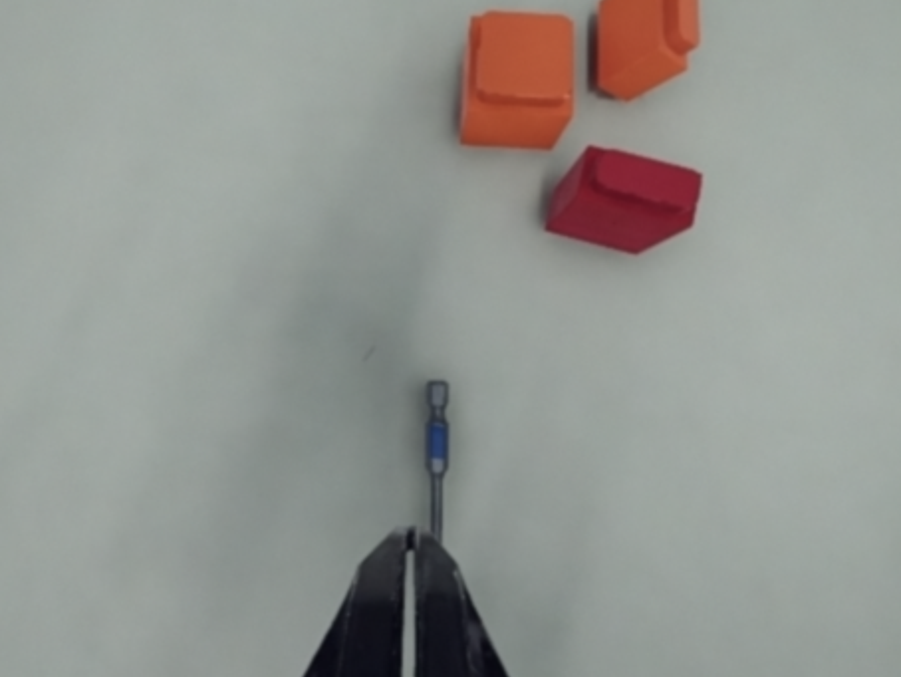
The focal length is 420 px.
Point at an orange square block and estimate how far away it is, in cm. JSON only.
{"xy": [499, 60], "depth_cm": 12.0}
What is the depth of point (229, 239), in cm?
13.9
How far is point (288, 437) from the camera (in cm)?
13.0
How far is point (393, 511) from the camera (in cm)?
12.7
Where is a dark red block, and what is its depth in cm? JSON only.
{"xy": [612, 195], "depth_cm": 10.9}
